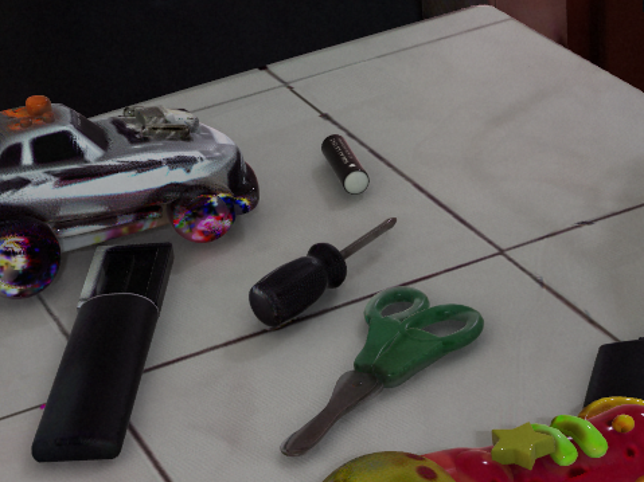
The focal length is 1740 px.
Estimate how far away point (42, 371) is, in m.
0.797
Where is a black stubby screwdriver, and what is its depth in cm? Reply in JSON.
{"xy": [292, 294], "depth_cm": 78.9}
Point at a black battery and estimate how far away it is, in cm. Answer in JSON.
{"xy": [339, 155], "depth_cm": 91.1}
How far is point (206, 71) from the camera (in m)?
2.086
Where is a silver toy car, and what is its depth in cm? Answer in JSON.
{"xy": [54, 160], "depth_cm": 84.3}
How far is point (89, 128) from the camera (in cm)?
86.0
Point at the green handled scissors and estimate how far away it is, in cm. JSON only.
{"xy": [398, 349], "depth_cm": 75.5}
